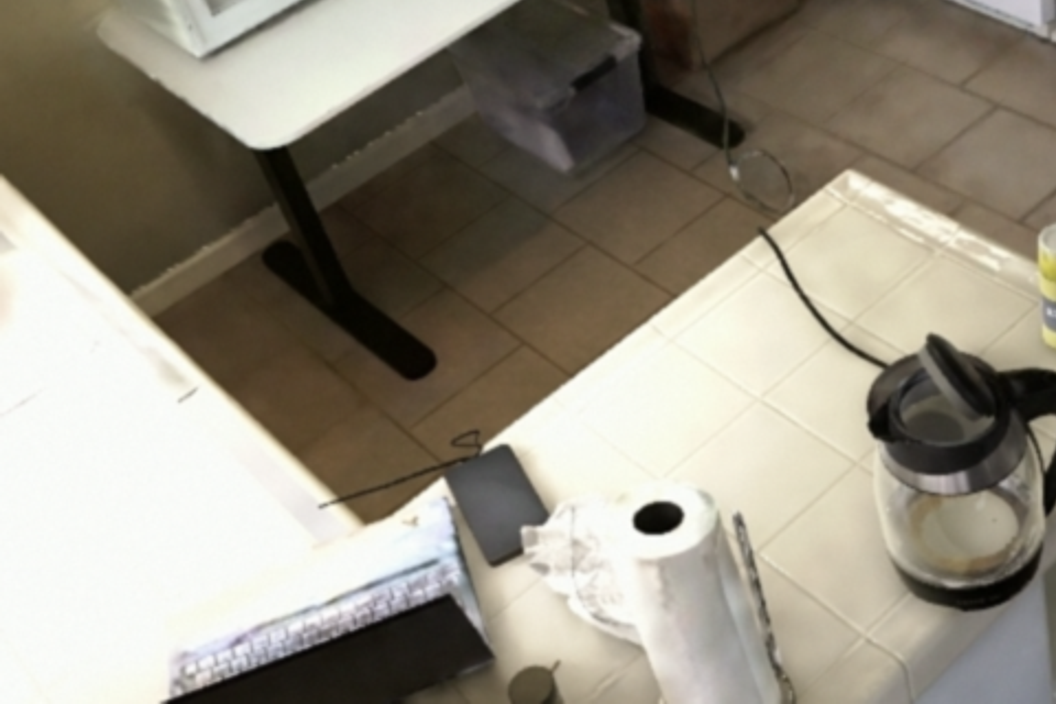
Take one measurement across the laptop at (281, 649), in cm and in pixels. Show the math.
True span ≈ 32.3 cm
Edge pixels: (169, 692), (472, 578)
Span in pixels = √((472 − 169)² + (692 − 578)²) = 324 px
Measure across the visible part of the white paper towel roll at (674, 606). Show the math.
True span ≈ 9.9 cm
Edge pixels: (634, 620), (743, 582)
Span in pixels = √((743 − 634)² + (620 − 582)²) = 115 px
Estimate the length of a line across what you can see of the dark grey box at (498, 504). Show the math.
True span ≈ 8.2 cm
Edge pixels: (466, 521), (534, 487)
Span in pixels = √((534 − 466)² + (521 − 487)²) = 76 px
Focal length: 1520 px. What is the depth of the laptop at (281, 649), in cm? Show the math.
Distance = focal length × true span ÷ span in pixels = 1520 × 32.3 ÷ 324 = 151.5 cm
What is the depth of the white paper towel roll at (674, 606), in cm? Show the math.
Distance = focal length × true span ÷ span in pixels = 1520 × 9.9 ÷ 115 = 130.9 cm
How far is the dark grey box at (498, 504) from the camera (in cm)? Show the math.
Distance = focal length × true span ÷ span in pixels = 1520 × 8.2 ÷ 76 = 164.0 cm
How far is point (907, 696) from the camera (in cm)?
145.3
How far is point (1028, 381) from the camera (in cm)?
138.7
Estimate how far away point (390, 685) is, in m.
1.46
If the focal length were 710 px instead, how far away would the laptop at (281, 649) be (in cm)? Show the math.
Distance = focal length × true span ÷ span in pixels = 710 × 32.3 ÷ 324 = 70.8 cm
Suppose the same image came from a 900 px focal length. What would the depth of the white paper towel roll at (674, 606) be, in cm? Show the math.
Distance = focal length × true span ÷ span in pixels = 900 × 9.9 ÷ 115 = 77.5 cm
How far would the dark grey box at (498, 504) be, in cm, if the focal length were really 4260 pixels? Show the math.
Distance = focal length × true span ÷ span in pixels = 4260 × 8.2 ÷ 76 = 459.6 cm
